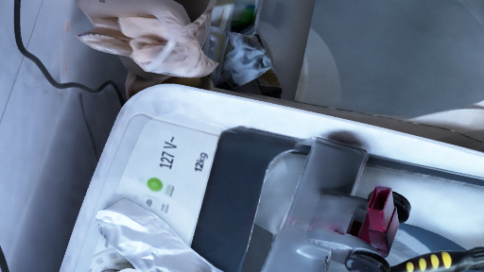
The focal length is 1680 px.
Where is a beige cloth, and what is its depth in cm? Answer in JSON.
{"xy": [114, 22], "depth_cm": 208.8}
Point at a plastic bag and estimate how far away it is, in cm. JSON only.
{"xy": [167, 250], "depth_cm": 198.5}
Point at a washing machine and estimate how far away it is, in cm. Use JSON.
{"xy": [136, 158], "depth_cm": 205.0}
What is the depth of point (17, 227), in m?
2.002
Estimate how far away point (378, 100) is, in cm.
218.8
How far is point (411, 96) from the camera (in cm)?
219.2
